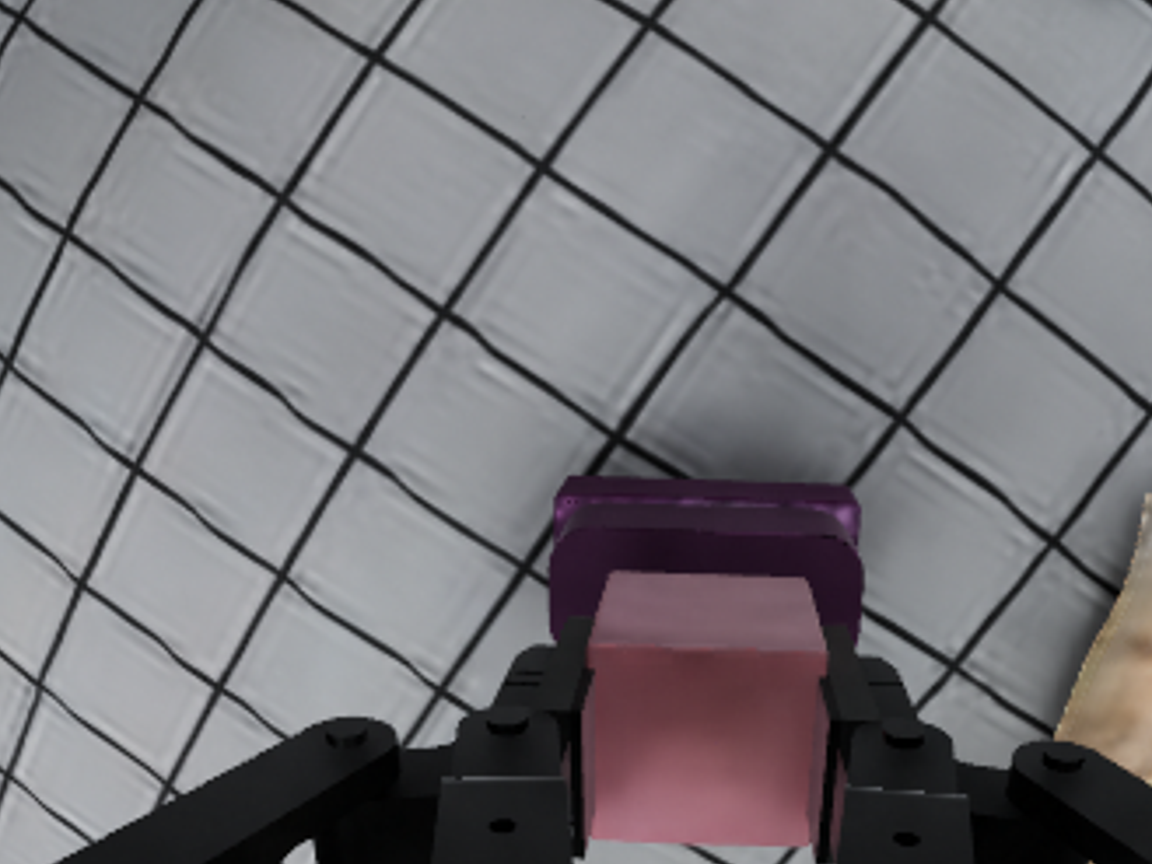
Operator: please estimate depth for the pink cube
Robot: 0.140 meters
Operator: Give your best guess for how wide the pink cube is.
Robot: 0.030 meters
